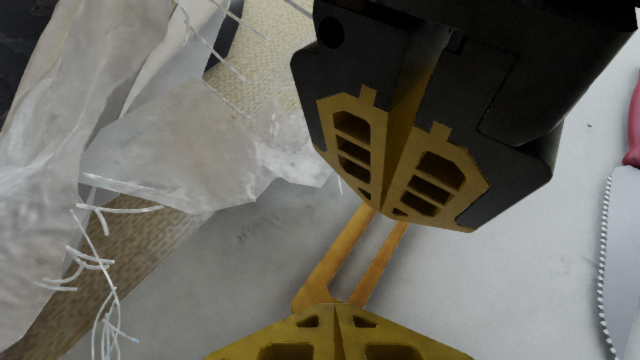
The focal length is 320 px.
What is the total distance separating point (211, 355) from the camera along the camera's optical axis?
64 millimetres

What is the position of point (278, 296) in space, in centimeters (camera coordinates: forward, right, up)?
(13.8, -1.8, -4.9)

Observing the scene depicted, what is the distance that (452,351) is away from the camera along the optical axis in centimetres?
6.6

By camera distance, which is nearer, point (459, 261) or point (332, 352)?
point (332, 352)

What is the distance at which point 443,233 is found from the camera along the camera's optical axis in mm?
154

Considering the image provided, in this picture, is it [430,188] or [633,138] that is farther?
[633,138]

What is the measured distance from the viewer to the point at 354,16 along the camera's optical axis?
5.8 cm

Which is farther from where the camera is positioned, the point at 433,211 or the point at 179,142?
the point at 179,142

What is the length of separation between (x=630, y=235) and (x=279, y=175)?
0.162 m

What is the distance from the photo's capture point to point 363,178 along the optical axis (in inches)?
4.11

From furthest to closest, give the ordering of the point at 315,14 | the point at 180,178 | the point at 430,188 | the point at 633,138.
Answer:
the point at 633,138 > the point at 180,178 > the point at 430,188 > the point at 315,14

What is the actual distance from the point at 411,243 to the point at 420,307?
0.028m

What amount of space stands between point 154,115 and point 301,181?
6.5 cm

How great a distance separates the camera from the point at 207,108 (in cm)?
13.1

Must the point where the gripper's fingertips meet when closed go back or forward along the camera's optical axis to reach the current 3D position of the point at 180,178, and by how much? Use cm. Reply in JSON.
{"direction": "forward", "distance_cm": 2.8}

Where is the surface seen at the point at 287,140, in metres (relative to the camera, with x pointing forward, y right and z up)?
(0.156, -0.016, 0.019)

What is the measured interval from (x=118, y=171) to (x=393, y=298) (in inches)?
4.51

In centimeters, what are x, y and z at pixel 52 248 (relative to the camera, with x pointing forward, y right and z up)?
(9.0, -7.4, -1.9)

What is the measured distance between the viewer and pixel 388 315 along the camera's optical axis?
0.134 metres

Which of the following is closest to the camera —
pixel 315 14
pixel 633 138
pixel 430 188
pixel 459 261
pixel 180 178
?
pixel 315 14

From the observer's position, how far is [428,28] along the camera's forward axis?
0.062 m

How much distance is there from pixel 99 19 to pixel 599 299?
0.224m

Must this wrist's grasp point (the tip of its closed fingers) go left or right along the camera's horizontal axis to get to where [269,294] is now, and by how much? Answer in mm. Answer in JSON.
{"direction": "left", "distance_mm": 25}

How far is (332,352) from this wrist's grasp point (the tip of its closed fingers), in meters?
0.028

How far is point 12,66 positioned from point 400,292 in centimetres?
33.5

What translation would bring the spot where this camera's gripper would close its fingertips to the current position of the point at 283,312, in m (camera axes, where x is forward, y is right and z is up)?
(0.042, -0.019, -0.016)

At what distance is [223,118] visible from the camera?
136 millimetres
